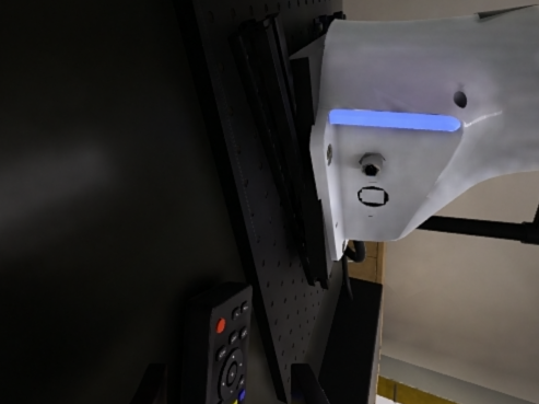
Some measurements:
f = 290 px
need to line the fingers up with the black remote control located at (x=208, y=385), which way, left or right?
Left
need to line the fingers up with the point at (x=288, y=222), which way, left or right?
Right
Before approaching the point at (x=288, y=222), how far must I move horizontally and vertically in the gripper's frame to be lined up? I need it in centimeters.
Right by 5.6 centimeters, up by 6.1 centimeters
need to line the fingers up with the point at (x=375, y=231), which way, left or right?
Right
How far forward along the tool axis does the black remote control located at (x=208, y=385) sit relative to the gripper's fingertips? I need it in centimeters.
~4.0 centimeters
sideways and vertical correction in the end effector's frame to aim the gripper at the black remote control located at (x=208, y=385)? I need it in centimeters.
Left by 1.2 centimeters, down by 2.2 centimeters
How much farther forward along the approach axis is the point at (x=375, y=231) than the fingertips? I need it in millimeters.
~143 millimeters
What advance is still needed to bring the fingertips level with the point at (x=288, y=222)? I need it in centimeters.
~15.8 centimeters
